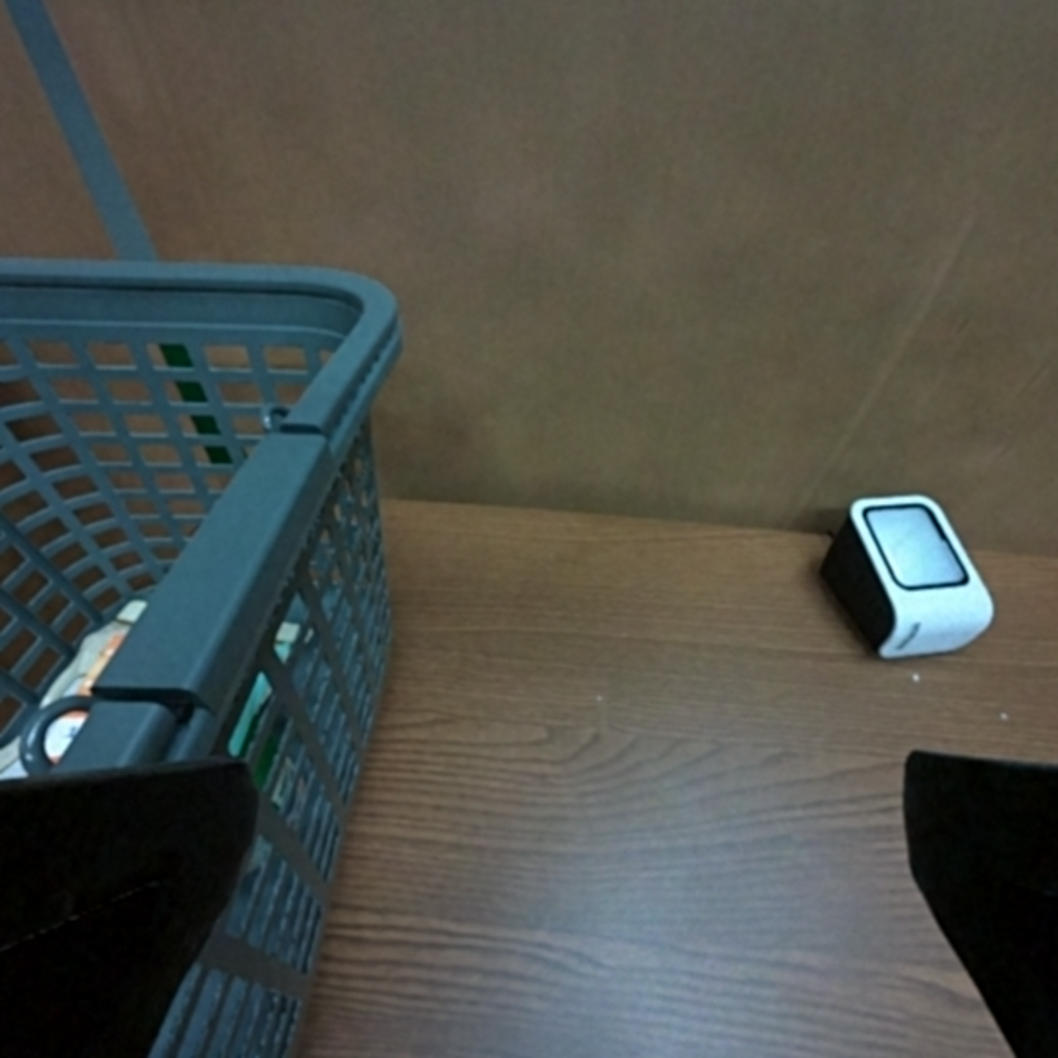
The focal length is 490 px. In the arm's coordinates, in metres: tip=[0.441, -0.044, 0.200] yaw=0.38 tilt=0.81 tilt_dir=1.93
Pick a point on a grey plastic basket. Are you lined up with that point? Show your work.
Grey plastic basket: pixel (225, 607)
Spot straight below the gripper: (520, 1003)
Error right in the picture ~ -0.071 m
Error up in the picture ~ 0.048 m
Picture right, in the arm's axes = (cos(yaw), sin(yaw)) = (cos(0.38), sin(0.38)) = (0.929, 0.371)
Picture up, in the arm's axes = (-sin(yaw), cos(yaw)) = (-0.371, 0.929)
Move = error right * picture right + error up * picture up = -0.071 * (0.929, 0.371) + 0.048 * (-0.371, 0.929) = (-0.084, 0.018) m
New position = tip + move = (0.441, -0.044) + (-0.084, 0.018) = (0.357, -0.026) m
Length of the move = sqrt((-0.084)**2 + 0.018**2) = 0.086 m
Lined up (within 0.02 m)? 0.086 >= 0.02, so no
